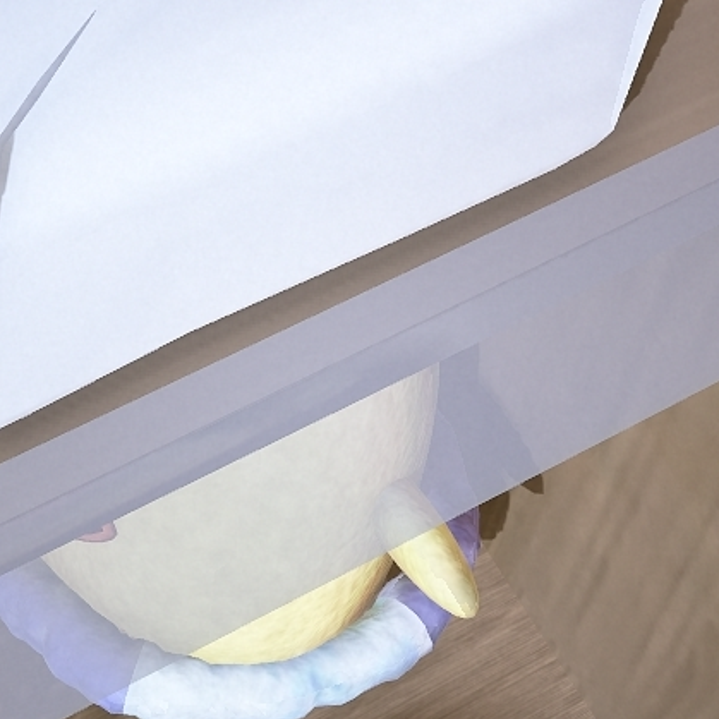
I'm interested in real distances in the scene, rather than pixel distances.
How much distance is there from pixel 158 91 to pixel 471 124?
0.201 ft

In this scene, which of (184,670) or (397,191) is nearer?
(397,191)

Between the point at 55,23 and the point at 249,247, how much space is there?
5.2 centimetres

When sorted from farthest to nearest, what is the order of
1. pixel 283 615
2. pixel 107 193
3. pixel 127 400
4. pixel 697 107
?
1. pixel 283 615
2. pixel 697 107
3. pixel 127 400
4. pixel 107 193

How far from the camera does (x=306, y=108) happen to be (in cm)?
33.7

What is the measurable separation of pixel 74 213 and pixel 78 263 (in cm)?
1.2

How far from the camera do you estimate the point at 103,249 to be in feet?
1.110

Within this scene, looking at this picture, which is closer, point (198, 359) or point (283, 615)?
point (198, 359)

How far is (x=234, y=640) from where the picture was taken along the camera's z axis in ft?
2.180

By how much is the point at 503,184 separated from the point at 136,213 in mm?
85

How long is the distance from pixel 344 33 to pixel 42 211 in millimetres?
53

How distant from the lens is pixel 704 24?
435mm

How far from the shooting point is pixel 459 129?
36.8cm

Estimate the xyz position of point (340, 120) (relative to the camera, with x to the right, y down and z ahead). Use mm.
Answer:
(-3, -36, 343)

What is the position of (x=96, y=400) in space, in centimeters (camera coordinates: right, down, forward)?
(-4.4, 0.7, 38.4)

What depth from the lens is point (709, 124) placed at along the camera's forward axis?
0.425 metres

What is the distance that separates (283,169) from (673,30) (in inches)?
4.63

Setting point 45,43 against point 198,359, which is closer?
point 45,43

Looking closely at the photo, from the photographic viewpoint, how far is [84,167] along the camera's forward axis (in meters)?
0.326

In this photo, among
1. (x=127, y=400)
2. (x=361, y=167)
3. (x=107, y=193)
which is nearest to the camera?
(x=107, y=193)

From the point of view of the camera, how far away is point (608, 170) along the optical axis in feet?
1.370

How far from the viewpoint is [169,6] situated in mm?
336

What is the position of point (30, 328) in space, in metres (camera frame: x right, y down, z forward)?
(-0.050, -0.005, 0.347)
